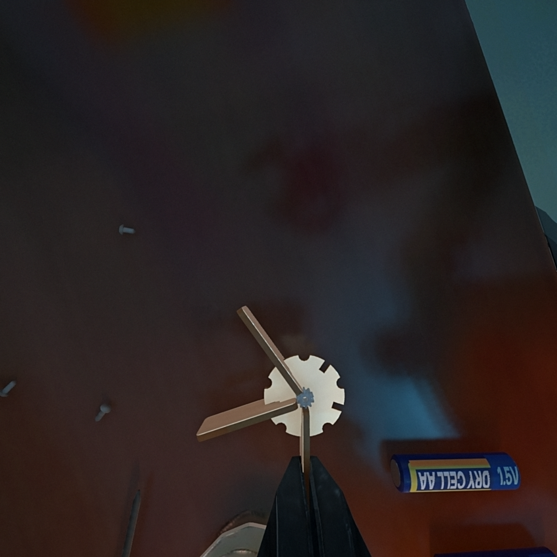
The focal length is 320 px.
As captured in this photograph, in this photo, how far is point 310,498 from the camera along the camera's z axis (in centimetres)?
9.7

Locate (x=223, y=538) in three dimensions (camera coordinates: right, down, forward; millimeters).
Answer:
(-23, 109, 133)

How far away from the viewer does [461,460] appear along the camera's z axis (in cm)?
13.1

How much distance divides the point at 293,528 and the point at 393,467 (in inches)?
2.91

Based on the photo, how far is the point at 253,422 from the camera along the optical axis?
0.104 m

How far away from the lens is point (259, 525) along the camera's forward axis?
13.5cm

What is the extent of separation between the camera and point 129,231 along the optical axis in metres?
0.139

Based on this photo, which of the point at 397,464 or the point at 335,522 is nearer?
the point at 335,522

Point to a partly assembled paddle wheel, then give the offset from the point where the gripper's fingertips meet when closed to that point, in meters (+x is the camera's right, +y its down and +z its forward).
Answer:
(296, 384), offset (-0.003, -0.030, -0.008)

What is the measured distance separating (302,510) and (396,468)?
0.066 meters

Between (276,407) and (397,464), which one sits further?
(397,464)

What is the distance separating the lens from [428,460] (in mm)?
131

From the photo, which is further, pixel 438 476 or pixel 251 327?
pixel 438 476

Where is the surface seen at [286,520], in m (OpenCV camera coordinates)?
(0.002, 0.062, 0.081)

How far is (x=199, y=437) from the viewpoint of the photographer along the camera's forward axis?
0.104 m

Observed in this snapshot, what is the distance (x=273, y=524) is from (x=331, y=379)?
45 mm

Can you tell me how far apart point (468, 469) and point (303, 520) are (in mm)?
87

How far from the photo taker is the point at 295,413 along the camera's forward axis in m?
0.111
